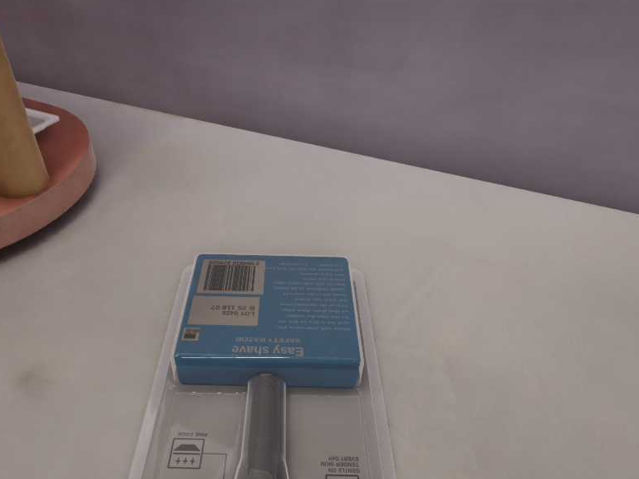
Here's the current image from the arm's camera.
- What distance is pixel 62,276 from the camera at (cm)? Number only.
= 26
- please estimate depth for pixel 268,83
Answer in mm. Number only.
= 388
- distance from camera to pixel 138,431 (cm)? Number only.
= 19
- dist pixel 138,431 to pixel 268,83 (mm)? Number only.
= 286
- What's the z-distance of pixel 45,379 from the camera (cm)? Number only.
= 21
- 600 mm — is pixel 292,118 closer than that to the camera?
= yes
